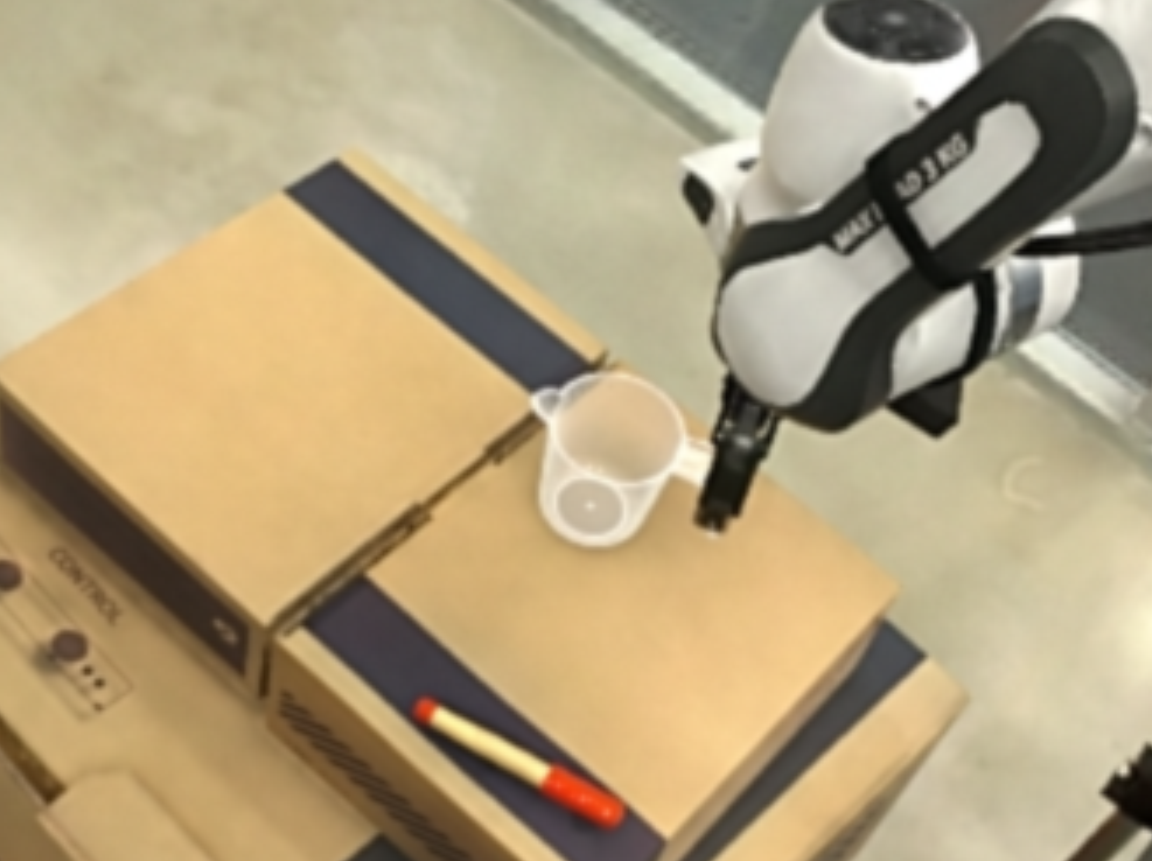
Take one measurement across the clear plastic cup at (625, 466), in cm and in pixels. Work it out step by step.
Actual span ≈ 9.9 cm
Opposite edges: (619, 374), (631, 535)
Span in pixels = √((631 - 619)² + (535 - 374)²) = 161 px
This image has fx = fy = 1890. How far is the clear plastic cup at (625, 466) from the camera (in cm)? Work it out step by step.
Distance from the camera = focal length · actual span / span in pixels = 1890 · 9.9 / 161 = 116.2 cm
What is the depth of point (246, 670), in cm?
115.3
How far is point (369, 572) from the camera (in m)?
1.127
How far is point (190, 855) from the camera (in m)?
1.094
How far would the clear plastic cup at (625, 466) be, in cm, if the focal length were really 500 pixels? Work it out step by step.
Distance from the camera = focal length · actual span / span in pixels = 500 · 9.9 / 161 = 30.7 cm
